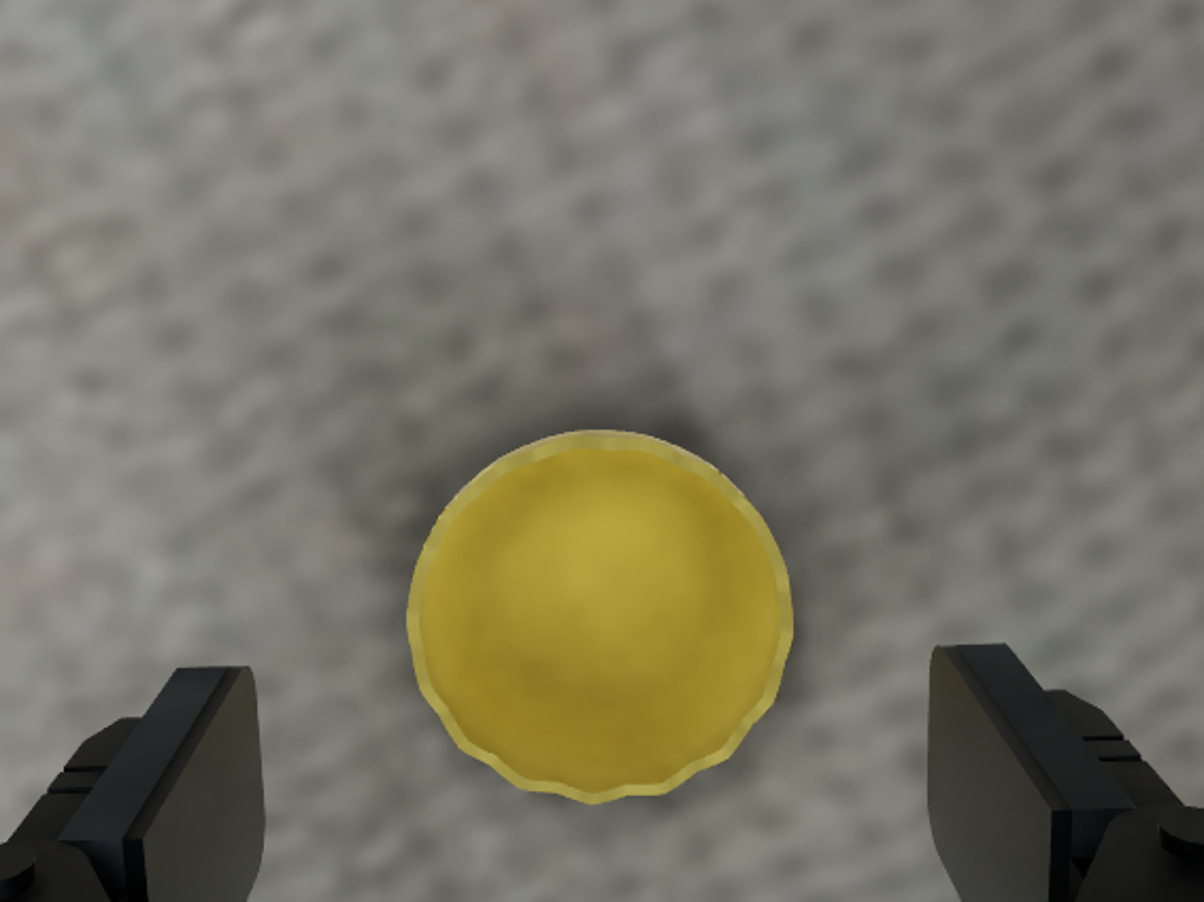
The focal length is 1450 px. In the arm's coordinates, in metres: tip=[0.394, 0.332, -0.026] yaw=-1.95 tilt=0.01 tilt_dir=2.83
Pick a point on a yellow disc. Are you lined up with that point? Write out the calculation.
Yellow disc: pixel (596, 547)
Spot straight below the gripper: (590, 589)
Offset right in the image ~ 0.001 m
Offset up in the image ~ 0.006 m
Image right, in the arm's axes = (cos(yaw), sin(yaw)) = (cos(-1.95), sin(-1.95)) = (-0.370, -0.929)
Image up, in the arm's axes = (-sin(yaw), cos(yaw)) = (0.929, -0.370)
Move = offset right * image right + offset up * image up = 0.001 * (-0.370, -0.929) + 0.006 * (0.929, -0.370) = (0.005, -0.003) m
Target = tip + move = (0.394, 0.332) + (0.005, -0.003) = (0.399, 0.329) m
Length of the move = sqrt(0.005**2 + (-0.003)**2) = 0.006 m
Lined up (within 0.02 m)? 0.006 < 0.02, so yes
